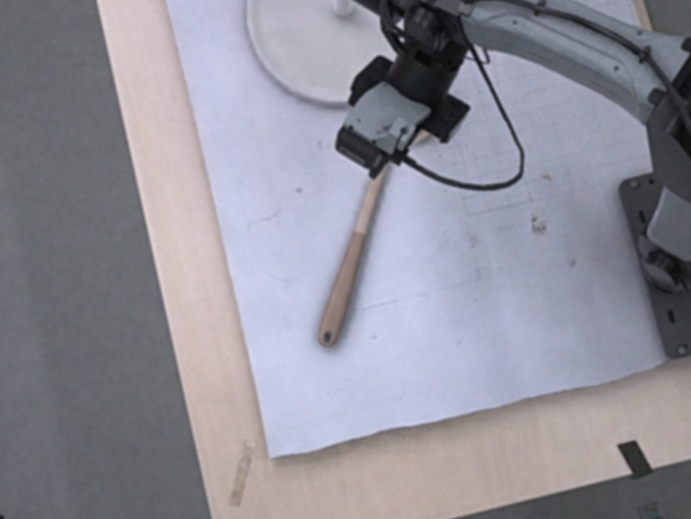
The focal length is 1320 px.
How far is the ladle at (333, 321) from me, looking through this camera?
roughly 4.6ft
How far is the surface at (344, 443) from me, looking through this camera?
roughly 4.6ft
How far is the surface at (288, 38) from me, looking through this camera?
roughly 4.8ft
